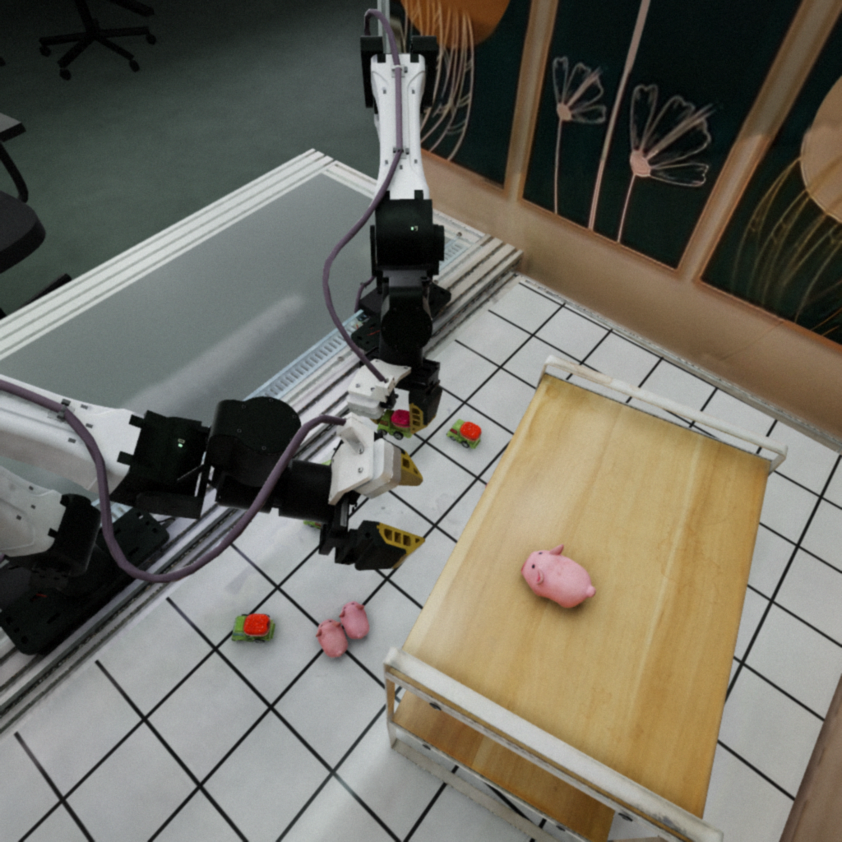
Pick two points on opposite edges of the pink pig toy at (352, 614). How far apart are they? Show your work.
Real span ~ 4.6 cm
Edges: (349, 602), (359, 638)
Span in the image = sqrt((359 - 349)**2 + (638 - 602)**2) = 37 px
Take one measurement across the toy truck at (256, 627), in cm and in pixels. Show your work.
Real span ~ 5.0 cm
Edges: (233, 626), (274, 629)
Span in the image = sqrt((274 - 233)**2 + (629 - 626)**2) = 41 px
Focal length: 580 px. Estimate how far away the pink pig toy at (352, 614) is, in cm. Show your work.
Distance from the camera = focal length * real span / span in the image = 580 * 4.6 / 37 = 72.1 cm
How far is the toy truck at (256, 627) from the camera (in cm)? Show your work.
Distance from the camera = focal length * real span / span in the image = 580 * 5.0 / 41 = 70.7 cm
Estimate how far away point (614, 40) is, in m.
0.815
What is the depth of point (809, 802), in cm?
61.3
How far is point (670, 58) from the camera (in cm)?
78.5
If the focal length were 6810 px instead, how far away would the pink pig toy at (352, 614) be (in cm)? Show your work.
Distance from the camera = focal length * real span / span in the image = 6810 * 4.6 / 37 = 846.6 cm
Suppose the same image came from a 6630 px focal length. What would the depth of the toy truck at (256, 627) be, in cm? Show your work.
Distance from the camera = focal length * real span / span in the image = 6630 * 5.0 / 41 = 808.5 cm
